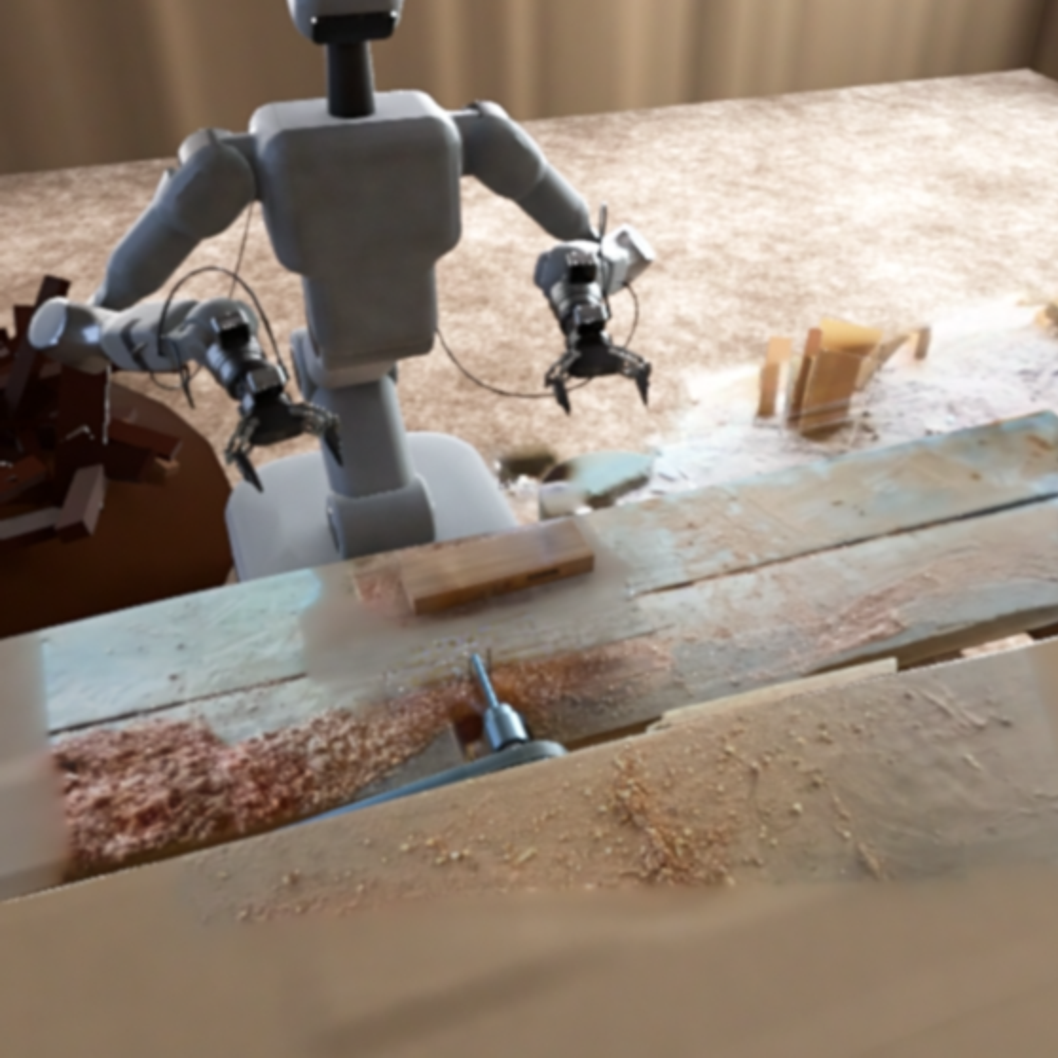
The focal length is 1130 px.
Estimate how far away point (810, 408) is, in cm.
318.5
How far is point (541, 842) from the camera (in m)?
1.032
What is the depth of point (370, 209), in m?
1.708
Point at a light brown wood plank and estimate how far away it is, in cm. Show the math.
Position in the image: (473, 581)
Opposite edges: (403, 588), (587, 543)
Size in the image = sqrt((587 - 403)^2 + (588 - 543)^2) = 189 px
Actual size: about 24.5 cm
Distance = focal length * actual size / size in the image = 1130 * 24.5 / 189 = 146.5 cm
